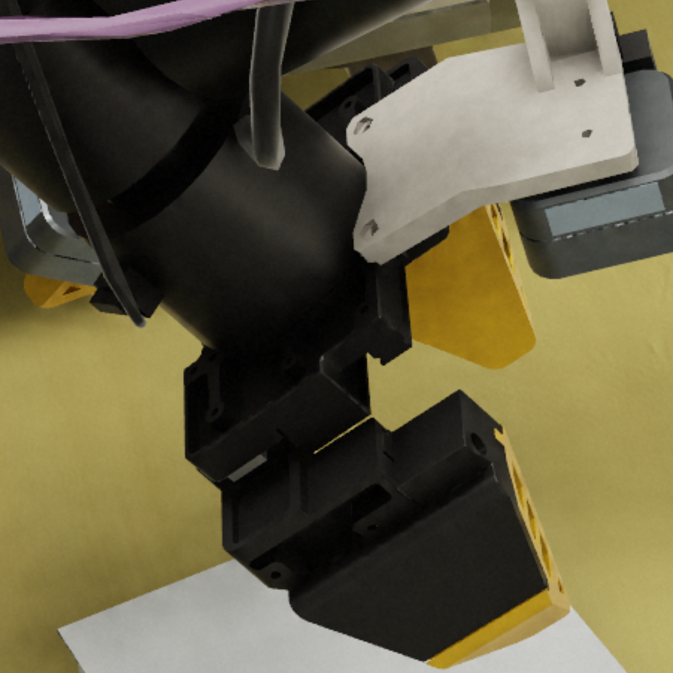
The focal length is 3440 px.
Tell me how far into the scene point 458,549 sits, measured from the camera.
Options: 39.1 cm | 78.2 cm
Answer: 78.2 cm
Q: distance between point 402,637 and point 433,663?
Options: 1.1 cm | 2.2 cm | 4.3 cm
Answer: 1.1 cm
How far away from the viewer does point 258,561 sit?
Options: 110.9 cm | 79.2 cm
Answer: 79.2 cm
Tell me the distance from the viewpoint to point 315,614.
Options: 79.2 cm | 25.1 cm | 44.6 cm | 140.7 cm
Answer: 79.2 cm
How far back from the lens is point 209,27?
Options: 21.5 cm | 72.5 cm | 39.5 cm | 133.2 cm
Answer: 72.5 cm
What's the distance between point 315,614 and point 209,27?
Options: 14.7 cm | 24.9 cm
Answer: 14.7 cm
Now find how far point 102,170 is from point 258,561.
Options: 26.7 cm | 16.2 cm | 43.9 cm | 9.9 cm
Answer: 9.9 cm
